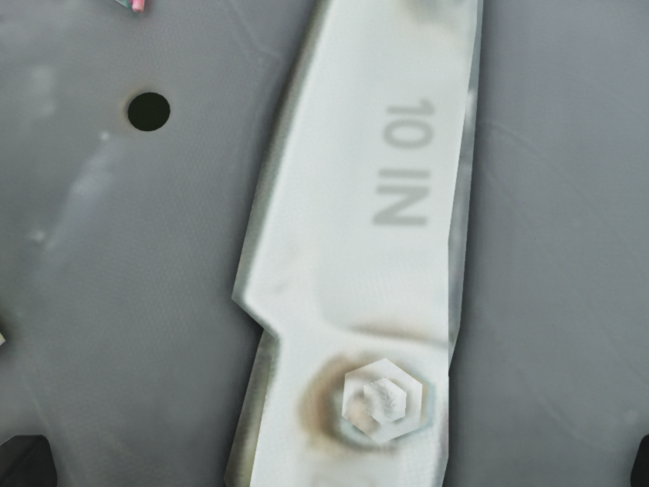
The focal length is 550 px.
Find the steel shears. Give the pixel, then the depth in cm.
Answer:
[349, 365], 8.8 cm

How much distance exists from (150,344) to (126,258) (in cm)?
1.8

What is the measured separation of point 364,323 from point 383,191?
23mm

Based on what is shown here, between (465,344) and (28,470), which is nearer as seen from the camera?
(28,470)

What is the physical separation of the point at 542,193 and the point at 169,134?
7.6 centimetres

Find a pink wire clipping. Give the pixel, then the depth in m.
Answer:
(136, 2), 0.117 m

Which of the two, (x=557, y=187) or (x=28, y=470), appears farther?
(x=557, y=187)

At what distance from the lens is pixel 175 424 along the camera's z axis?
0.326ft

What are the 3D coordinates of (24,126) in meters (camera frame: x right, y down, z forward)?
(-0.061, -0.024, 0.113)

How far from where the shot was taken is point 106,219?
108mm

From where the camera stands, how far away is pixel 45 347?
4.03 inches

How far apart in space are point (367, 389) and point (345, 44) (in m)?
0.06

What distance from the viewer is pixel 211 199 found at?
0.11m

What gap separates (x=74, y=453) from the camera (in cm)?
9.8

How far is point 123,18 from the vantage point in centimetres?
11.9

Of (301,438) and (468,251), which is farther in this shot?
(468,251)

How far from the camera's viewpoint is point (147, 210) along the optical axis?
109mm

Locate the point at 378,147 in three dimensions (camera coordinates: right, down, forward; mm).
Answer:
(9, -17, 97)

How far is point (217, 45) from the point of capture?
0.12 m
